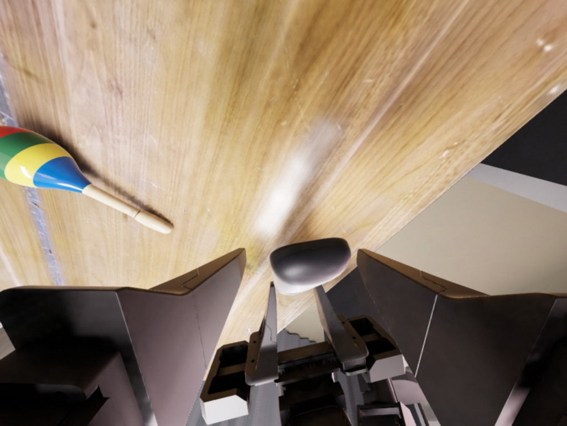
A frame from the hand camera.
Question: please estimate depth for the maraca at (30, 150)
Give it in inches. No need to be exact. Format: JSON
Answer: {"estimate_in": 7}

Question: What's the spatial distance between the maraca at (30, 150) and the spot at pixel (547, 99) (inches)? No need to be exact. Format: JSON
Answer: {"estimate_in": 19}

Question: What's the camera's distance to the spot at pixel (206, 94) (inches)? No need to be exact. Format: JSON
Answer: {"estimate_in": 6}

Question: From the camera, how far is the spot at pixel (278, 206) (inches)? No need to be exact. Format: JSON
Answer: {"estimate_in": 8}

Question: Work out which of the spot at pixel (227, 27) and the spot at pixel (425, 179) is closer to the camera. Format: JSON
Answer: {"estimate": "spot at pixel (227, 27)"}

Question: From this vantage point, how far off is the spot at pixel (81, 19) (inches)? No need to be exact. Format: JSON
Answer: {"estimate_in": 6}

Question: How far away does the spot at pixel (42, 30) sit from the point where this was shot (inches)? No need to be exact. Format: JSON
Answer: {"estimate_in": 6}

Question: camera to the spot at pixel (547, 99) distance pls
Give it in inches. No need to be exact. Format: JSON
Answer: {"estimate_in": 5}

